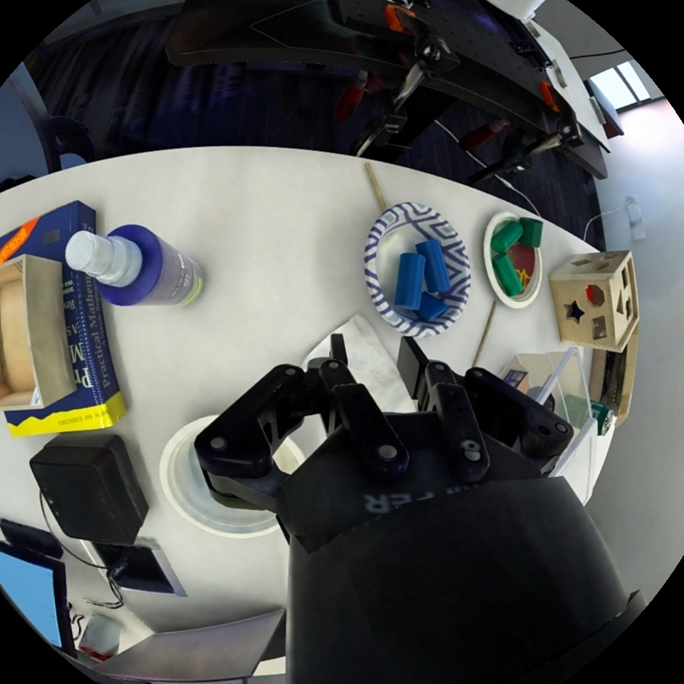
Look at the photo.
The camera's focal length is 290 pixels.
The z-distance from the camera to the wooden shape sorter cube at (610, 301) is 31 centimetres.
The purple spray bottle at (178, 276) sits 18 centimetres from the camera.
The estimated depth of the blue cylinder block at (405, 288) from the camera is 30 centimetres.
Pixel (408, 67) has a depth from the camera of 16 centimetres.
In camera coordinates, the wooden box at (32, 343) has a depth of 13 centimetres.
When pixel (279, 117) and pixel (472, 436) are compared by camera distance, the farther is pixel (279, 117).
